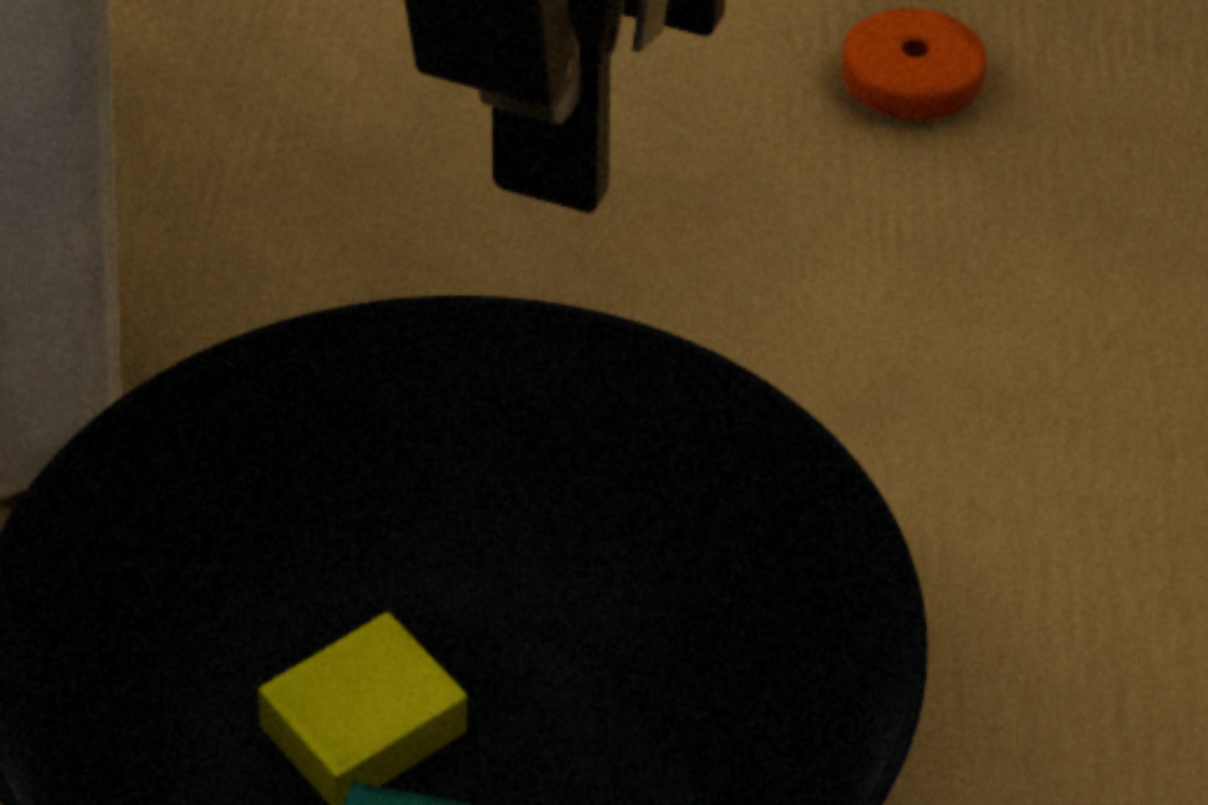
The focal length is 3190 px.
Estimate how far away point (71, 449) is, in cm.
60.1
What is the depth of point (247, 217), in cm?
76.0
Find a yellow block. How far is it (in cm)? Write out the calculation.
Pixel: (320, 726)
Edge pixels: (286, 757), (435, 664)
Size in pixels = sqrt((435 - 286)^2 + (757 - 664)^2) = 176 px
Actual size: about 3.4 cm
Depth = focal length * actual size / size in pixels = 3190 * 3.4 / 176 = 61.6 cm
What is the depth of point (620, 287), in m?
0.742
